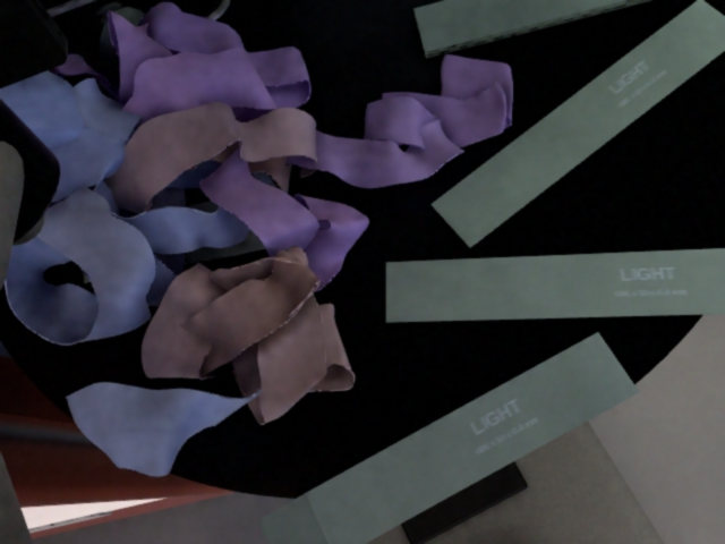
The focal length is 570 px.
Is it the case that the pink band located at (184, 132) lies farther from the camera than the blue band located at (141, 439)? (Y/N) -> Y
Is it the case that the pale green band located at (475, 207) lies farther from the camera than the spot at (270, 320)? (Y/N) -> Y
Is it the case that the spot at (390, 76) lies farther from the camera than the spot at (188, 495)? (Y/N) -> N
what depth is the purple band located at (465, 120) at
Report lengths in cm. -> approx. 48.4 cm
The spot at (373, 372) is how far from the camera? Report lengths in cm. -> approx. 44.4 cm
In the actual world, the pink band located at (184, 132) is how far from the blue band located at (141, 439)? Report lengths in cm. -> approx. 21.9 cm
